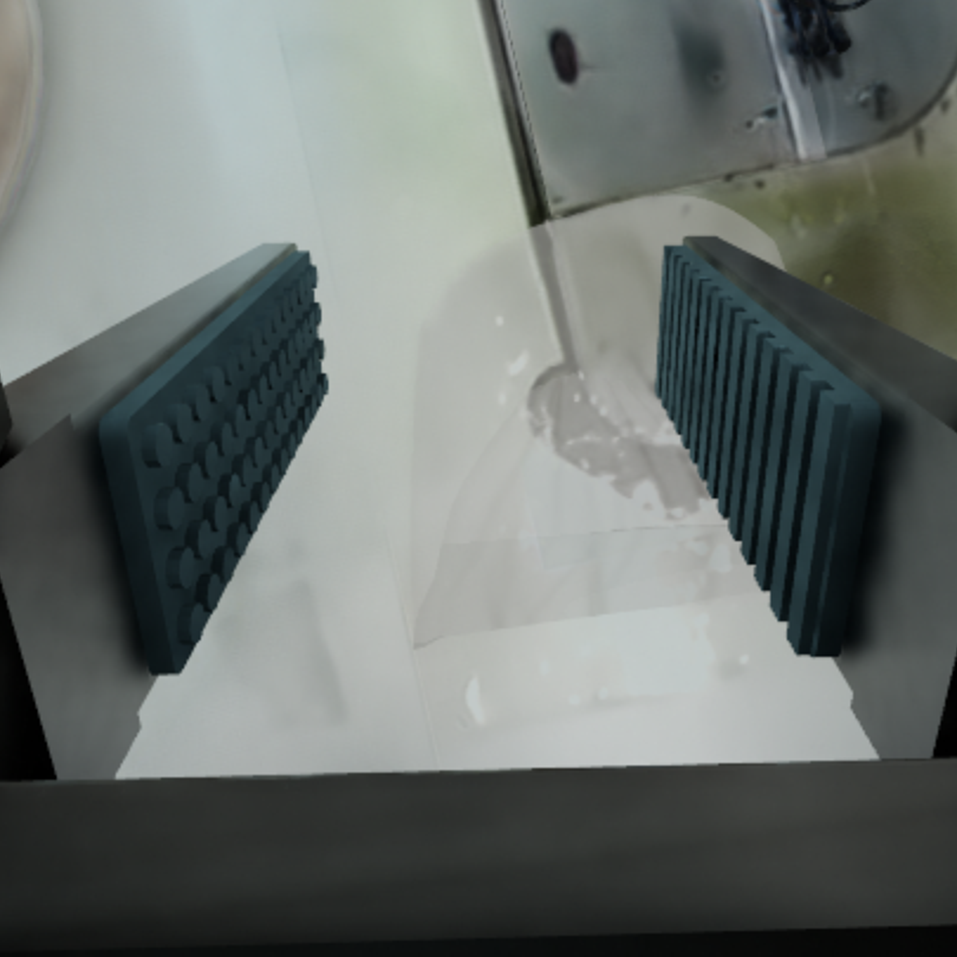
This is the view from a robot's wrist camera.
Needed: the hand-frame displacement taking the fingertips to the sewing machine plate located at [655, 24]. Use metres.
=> 0.035 m to the right; 0.044 m up; 0.074 m forward
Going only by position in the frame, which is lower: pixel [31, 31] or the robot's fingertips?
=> the robot's fingertips
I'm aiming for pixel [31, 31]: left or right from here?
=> left
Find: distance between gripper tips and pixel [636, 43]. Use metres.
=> 0.089 m
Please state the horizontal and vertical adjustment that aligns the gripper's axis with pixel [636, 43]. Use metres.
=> 0.031 m to the right; 0.040 m up
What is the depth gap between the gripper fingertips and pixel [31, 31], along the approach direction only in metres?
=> 0.070 m
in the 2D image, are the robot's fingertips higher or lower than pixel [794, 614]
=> higher
